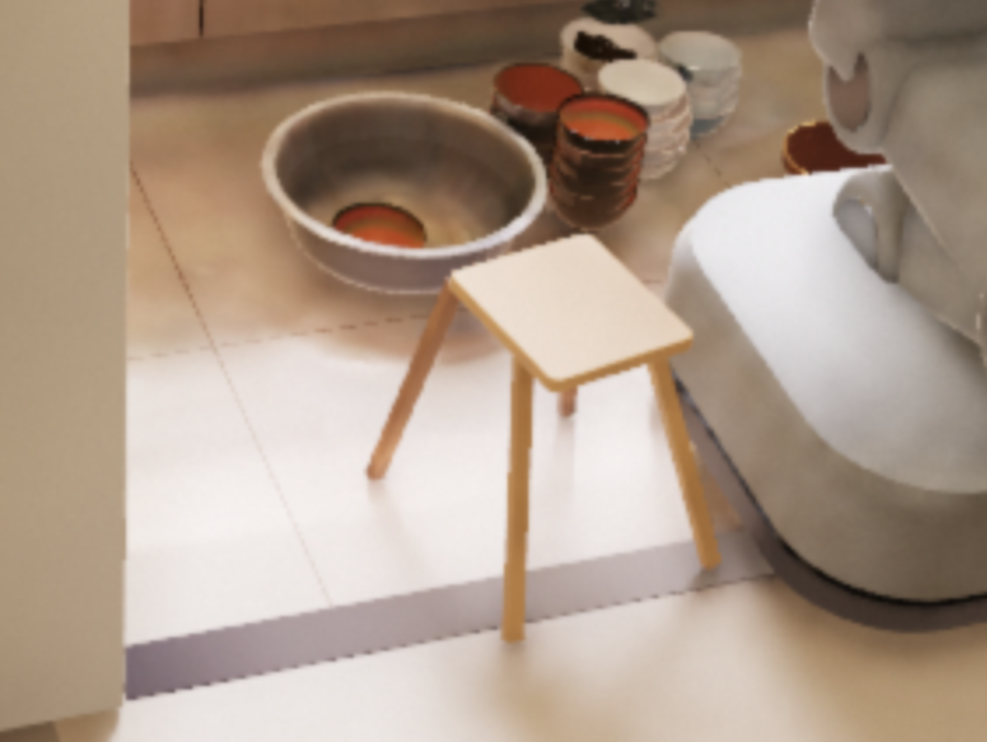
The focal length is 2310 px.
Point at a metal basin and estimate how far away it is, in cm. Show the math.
Pixel: (414, 134)
Edges: (270, 192), (545, 192)
Apparent size = 545 - 270 = 275 px
Real size ≈ 35.4 cm
Depth = focal length · real size / apparent size = 2310 · 35.4 / 275 = 297.4 cm
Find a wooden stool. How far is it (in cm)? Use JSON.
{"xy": [579, 309], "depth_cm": 247.0}
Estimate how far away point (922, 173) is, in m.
2.546
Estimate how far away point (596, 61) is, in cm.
320.0
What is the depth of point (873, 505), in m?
2.429
